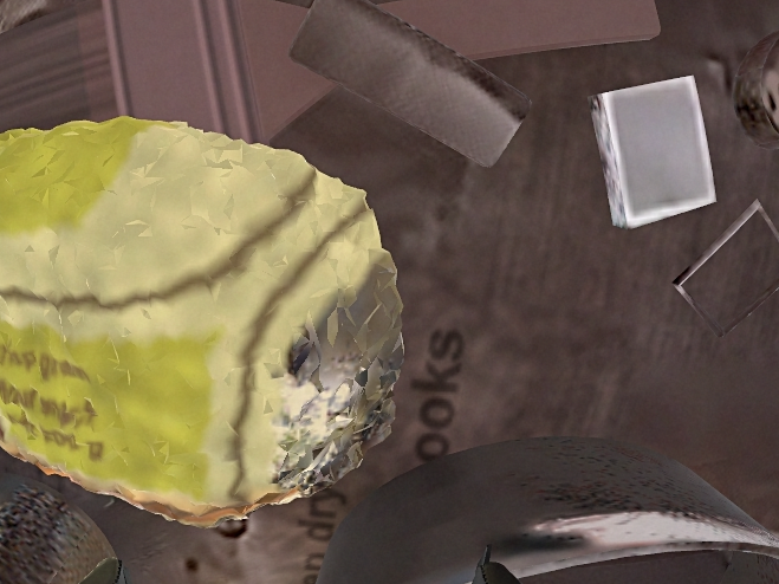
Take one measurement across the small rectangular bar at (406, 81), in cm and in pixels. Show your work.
True size: about 2.6 cm
Edge pixels: (390, 113), (432, 36)
Size in the image = sqrt((432 - 390)^2 + (113 - 36)^2) = 88 px
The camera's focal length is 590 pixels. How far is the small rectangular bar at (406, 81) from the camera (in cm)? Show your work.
Depth = focal length * true size / size in the image = 590 * 2.6 / 88 = 17.4 cm
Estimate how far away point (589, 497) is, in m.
0.144
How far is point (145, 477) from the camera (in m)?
0.155
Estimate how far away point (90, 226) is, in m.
0.133
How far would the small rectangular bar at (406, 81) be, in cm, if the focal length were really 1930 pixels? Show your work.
Depth = focal length * true size / size in the image = 1930 * 2.6 / 88 = 57.0 cm
